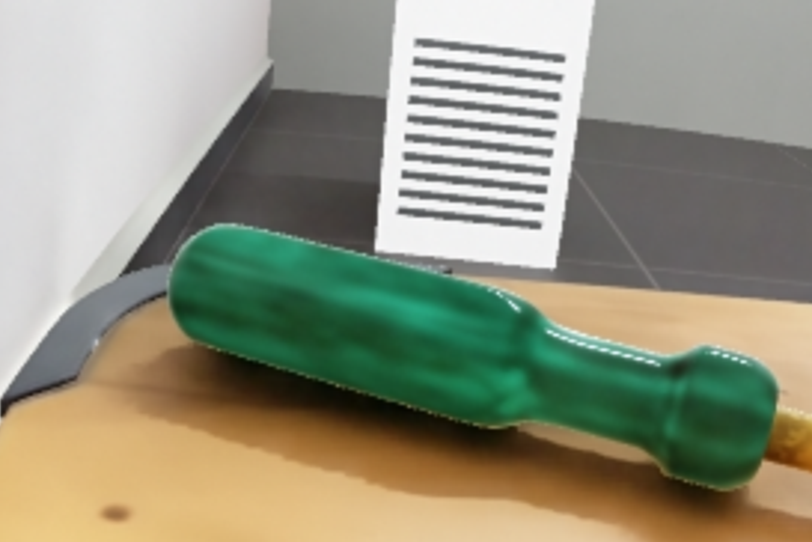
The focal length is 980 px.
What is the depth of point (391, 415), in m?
0.16
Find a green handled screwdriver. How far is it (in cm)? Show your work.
Pixel: (275, 302)
Edge pixels: (169, 272), (770, 432)
Span in the image = sqrt((770 - 169)^2 + (432 - 272)^2) = 622 px
True span: about 9.8 cm
Distance from the camera = focal length * true span / span in the image = 980 * 9.8 / 622 = 15.4 cm
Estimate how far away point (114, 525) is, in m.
0.12
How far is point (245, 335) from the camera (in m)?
0.16
